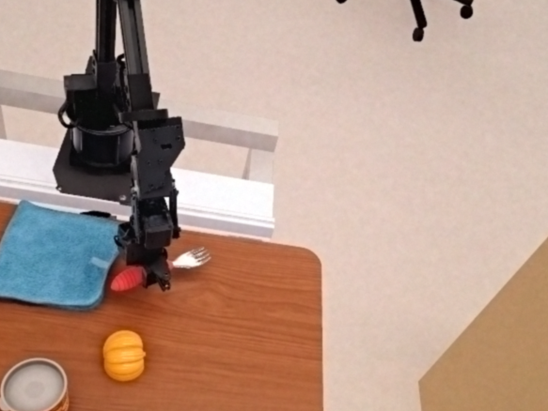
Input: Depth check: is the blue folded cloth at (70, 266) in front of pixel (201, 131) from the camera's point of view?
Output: yep
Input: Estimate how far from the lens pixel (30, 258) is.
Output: 0.818 m
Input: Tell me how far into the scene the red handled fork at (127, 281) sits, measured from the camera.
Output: 0.782 m
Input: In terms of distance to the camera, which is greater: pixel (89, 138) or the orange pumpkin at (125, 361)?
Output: pixel (89, 138)
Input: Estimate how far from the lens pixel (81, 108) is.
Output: 0.855 m
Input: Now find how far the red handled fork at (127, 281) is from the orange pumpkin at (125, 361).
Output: 0.097 m
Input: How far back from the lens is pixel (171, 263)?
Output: 0.817 m
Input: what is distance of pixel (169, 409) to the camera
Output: 0.742 m
